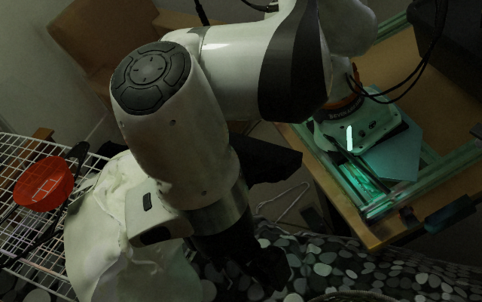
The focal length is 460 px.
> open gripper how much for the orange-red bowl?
12.0 cm
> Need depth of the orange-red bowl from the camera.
92.6 cm
